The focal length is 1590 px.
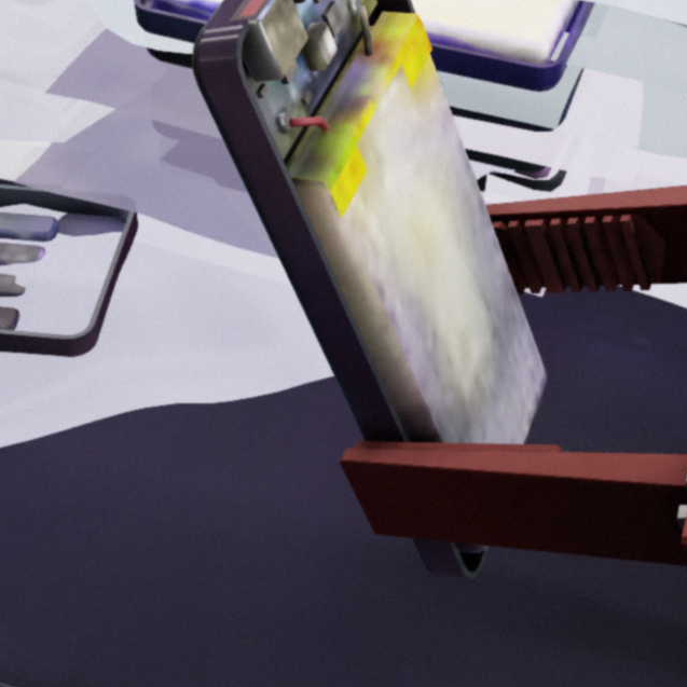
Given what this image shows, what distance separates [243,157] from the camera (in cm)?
27.3

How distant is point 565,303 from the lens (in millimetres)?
483

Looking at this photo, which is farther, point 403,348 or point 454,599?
point 454,599

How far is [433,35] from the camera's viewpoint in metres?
0.466

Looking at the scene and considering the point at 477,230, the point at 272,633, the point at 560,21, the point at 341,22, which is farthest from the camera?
the point at 560,21

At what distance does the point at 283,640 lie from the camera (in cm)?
40.0

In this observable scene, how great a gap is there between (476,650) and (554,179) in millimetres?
157

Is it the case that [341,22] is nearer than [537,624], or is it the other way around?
[341,22]

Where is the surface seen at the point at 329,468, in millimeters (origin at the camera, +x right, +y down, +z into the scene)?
(-4, 34, 439)

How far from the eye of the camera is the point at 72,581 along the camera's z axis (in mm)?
414

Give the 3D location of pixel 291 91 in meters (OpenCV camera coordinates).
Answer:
(-0.009, -0.046, 0.286)

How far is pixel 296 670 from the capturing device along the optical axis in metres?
0.394

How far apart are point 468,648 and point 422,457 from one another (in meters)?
0.109

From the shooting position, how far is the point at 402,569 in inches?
16.33

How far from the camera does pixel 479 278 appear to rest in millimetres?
337

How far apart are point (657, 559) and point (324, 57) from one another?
0.111m

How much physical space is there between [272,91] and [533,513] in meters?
0.093

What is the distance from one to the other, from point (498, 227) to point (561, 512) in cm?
8.2

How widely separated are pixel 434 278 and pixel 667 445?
151mm

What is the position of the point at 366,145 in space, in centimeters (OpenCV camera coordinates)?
(0.4, -3.7, 29.2)

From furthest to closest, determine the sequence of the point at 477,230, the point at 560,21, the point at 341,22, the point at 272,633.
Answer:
the point at 560,21 → the point at 272,633 → the point at 477,230 → the point at 341,22

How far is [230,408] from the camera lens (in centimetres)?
45.5

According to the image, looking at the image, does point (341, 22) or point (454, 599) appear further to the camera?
point (454, 599)
